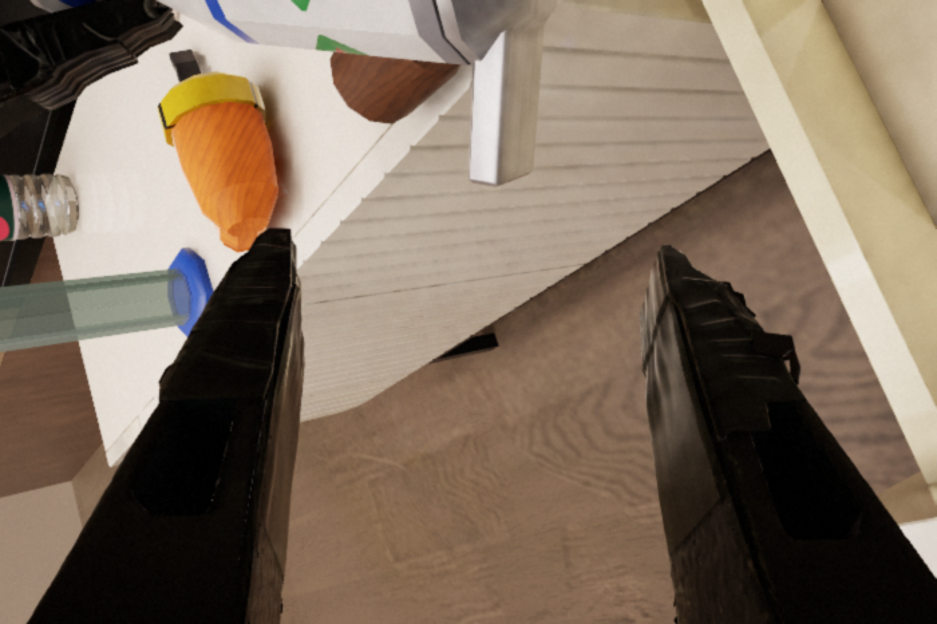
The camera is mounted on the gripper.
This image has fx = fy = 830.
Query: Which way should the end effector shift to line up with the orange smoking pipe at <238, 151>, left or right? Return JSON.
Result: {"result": "left"}
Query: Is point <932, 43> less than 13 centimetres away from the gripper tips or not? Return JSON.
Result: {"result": false}
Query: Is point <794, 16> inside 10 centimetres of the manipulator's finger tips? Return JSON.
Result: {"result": false}
